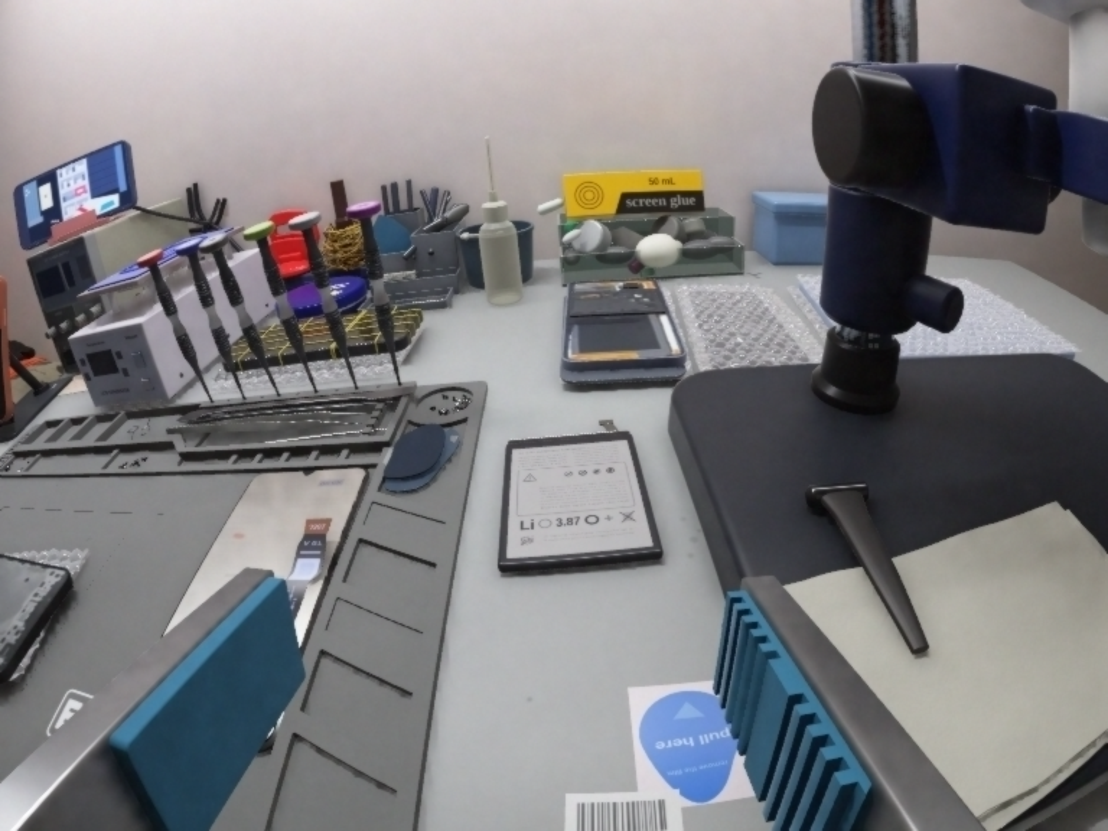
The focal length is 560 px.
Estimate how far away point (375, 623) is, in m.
0.188
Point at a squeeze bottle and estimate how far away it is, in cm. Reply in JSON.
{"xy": [499, 234], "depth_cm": 44.5}
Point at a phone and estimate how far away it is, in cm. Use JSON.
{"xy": [61, 196], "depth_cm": 40.8}
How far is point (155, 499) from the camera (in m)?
0.264
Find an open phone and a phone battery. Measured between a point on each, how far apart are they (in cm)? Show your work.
Open phone: at (608, 341), depth ≈ 36.3 cm
Phone battery: at (583, 486), depth ≈ 24.7 cm
Offset in the image plane ≈ 8.4 cm
Depth offset = 36.3 − 24.7 = 11.6 cm
Straight-line distance = √(offset in the image plane² + depth offset²) = √(8.4² + 11.6²) = 14.3 cm
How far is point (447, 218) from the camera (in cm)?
52.7
